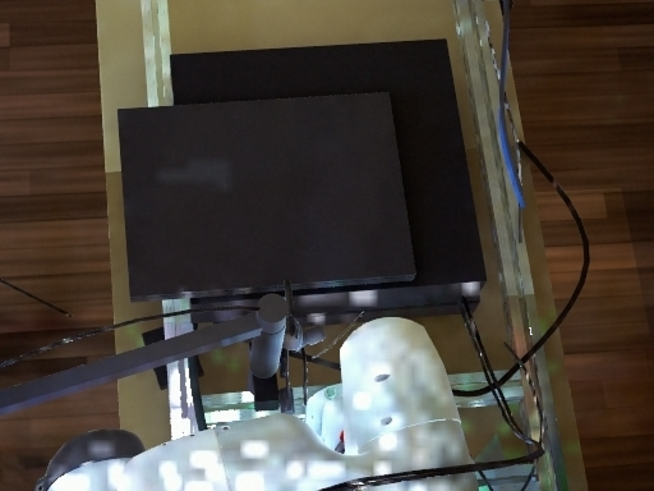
<question>If I'm looking through this camera, how far away is the closed laptop @ (228, 164)?</question>
<answer>~175 cm.</answer>
<question>Range to the spot at (346, 105)?</question>
<answer>~180 cm.</answer>
<question>Find the depth of the spot at (411, 56).</question>
<answer>~186 cm.</answer>
<question>Is the spot at (432, 35) more remote from the camera than the spot at (589, 235)? Write 1 for yes and 0 for no.</question>
<answer>0</answer>
